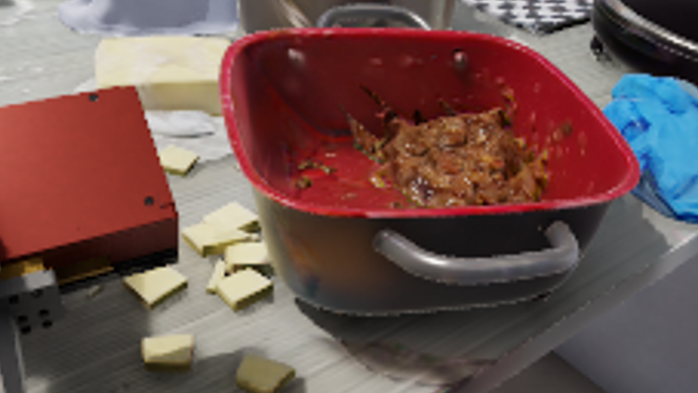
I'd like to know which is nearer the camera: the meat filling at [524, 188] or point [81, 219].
Point [81, 219]

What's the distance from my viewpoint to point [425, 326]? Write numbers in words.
Four hundred ninety-one millimetres

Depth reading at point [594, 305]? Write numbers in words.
Five hundred twenty-seven millimetres

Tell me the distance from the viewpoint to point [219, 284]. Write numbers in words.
Four hundred ninety-nine millimetres

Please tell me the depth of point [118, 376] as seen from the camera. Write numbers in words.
Four hundred forty-six millimetres

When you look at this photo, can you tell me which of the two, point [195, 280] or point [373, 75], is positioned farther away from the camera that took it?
Point [373, 75]

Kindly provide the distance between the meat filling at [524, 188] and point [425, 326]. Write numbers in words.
One hundred forty-six millimetres

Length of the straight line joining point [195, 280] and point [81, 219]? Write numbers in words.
One hundred seventy-five millimetres

